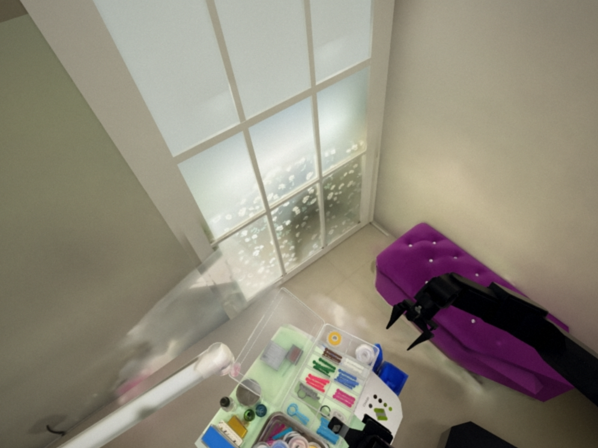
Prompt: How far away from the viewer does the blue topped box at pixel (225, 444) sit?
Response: Approx. 856 mm

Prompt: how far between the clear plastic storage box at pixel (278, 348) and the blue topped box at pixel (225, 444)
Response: Approx. 269 mm

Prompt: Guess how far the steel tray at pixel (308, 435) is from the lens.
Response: Approx. 927 mm

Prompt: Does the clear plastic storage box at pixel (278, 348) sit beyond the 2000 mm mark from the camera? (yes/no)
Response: No

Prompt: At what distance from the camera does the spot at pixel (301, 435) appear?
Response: Approx. 939 mm

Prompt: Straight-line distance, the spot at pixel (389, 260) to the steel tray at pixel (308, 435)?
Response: Approx. 1167 mm

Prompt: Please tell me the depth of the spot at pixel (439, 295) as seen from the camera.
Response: Approx. 884 mm

